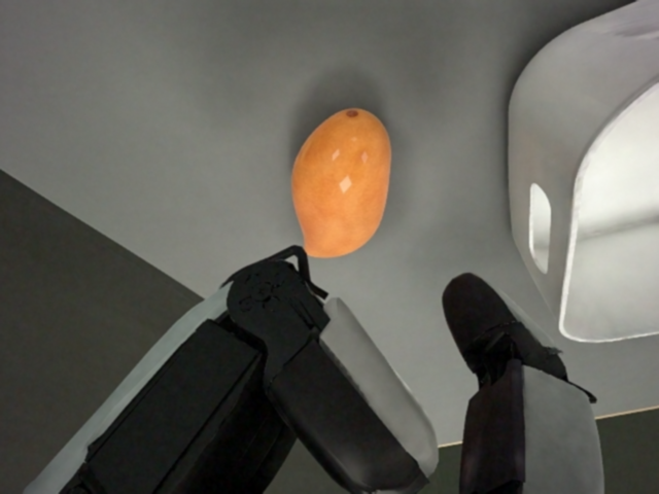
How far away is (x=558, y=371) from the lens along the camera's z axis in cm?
11.3

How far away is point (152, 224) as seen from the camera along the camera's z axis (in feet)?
0.923

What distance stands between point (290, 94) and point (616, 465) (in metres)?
1.148

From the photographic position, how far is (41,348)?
1.281ft

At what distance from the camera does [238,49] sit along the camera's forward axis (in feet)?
0.621

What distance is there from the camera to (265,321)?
63 mm

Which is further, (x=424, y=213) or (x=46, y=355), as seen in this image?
(x=46, y=355)

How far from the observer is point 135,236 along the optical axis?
0.290 m

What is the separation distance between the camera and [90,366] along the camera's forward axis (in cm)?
42.1

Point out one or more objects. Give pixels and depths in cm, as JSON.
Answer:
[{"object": "orange mango", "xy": [352, 167], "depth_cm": 18.2}]

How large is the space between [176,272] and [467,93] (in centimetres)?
29.6

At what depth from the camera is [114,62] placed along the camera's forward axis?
193mm

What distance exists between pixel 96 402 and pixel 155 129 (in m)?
0.378

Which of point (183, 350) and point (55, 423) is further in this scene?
point (55, 423)

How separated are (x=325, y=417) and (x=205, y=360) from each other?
26 mm

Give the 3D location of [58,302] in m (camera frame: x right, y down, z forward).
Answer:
(-0.358, 0.073, 0.426)

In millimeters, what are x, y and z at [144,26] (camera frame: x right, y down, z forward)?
(-104, -124, 181)
